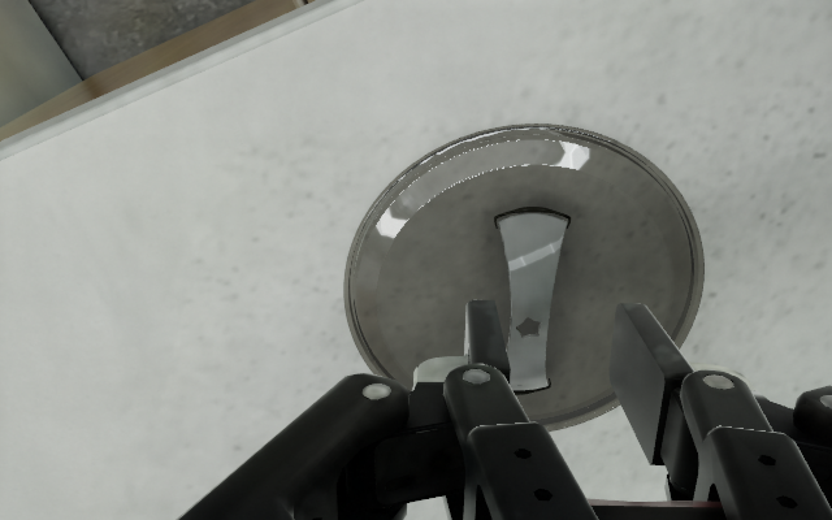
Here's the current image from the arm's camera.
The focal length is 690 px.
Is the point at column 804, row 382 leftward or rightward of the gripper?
right
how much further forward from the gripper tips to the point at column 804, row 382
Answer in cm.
5.6 centimetres
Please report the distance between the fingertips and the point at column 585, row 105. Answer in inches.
2.6 inches
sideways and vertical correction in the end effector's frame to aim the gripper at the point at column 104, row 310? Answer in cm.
13.7 centimetres left / 1.6 centimetres down
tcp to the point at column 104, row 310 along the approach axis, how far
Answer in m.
0.048 metres
